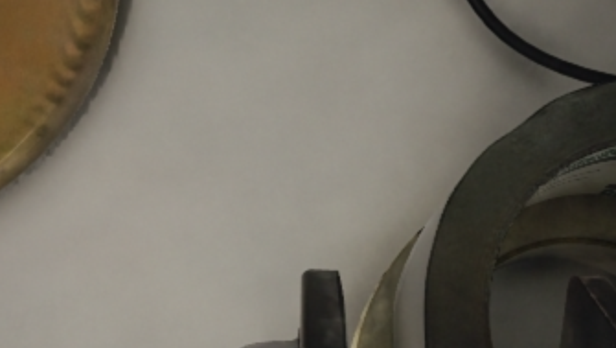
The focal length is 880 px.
Operator: For this image, determine the depth of pixel (48, 65).
Robot: 24.5 cm.
Operator: Hey, which is nearer the camera, pixel (114, 236) or pixel (490, 170)?
Robot: Pixel (490, 170).
Operator: Of the two, pixel (394, 330) and pixel (355, 133), which is closest to the camera?
Robot: Pixel (394, 330).
Operator: What depth would a depth sensor at the camera report for pixel (177, 111)?
Robot: 25.7 cm.
Operator: distance camera pixel (100, 30)
Robot: 25.2 cm.
Operator: How far is pixel (355, 133) away from pixel (48, 65)?
Robot: 8.9 cm.
